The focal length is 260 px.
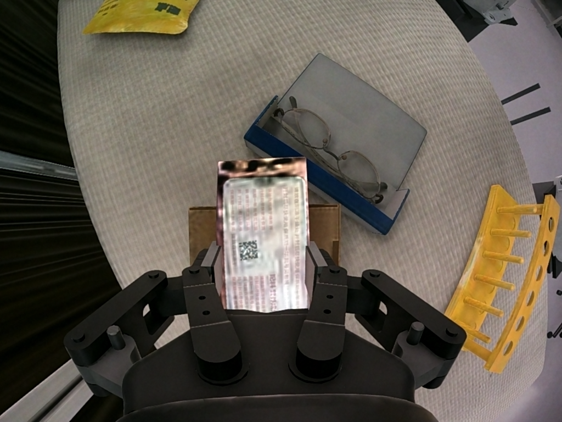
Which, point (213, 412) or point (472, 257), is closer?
point (213, 412)

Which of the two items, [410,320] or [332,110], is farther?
[332,110]

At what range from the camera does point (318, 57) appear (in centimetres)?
24.8

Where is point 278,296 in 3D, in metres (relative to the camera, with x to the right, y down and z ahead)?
(-0.001, 0.051, 0.146)

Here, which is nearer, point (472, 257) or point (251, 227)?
point (251, 227)

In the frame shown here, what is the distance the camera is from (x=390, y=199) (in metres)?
0.250

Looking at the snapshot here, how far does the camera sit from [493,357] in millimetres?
177

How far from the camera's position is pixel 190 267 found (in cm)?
10.9

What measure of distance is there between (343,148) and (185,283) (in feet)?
0.668

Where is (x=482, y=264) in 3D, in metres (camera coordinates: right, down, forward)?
(0.252, 0.067, 0.245)

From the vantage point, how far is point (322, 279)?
10.7 cm

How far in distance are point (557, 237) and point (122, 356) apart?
56.6 centimetres

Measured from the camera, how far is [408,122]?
0.829 feet

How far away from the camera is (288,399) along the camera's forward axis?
27mm

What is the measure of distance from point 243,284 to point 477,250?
28.5cm

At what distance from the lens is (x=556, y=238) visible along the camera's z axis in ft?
0.841

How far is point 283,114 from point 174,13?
0.624ft
